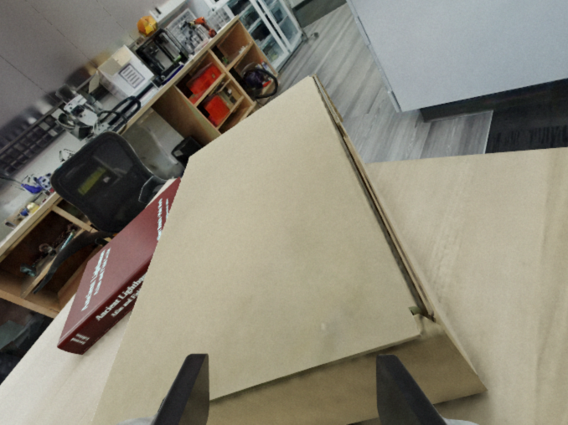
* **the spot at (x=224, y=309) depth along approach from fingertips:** 2.5 inches
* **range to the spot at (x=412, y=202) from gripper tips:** 7.3 inches
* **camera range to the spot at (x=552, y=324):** 5.7 inches
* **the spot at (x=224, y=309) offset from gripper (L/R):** left by 1.4 inches
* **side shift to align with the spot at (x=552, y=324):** right by 5.3 inches
